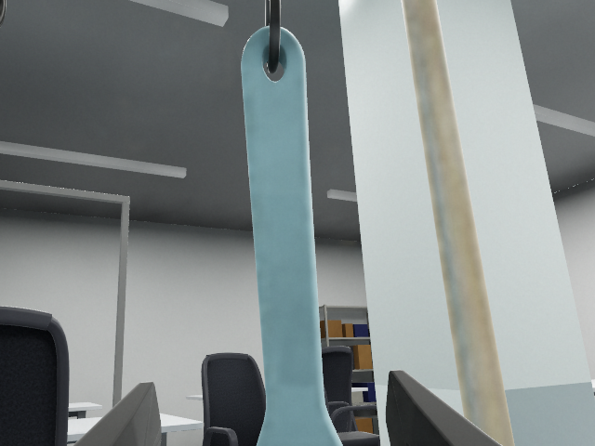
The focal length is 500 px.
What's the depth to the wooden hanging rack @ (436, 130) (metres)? ~0.210 metres
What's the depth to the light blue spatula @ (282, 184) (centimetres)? ~16.2 centimetres
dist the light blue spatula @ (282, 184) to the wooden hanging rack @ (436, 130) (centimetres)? ~8.3 centimetres
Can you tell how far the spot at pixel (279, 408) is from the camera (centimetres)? ~14.2 centimetres
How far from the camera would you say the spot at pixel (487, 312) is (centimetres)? ~19.0 centimetres
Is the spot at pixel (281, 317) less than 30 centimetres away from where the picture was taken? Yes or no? yes
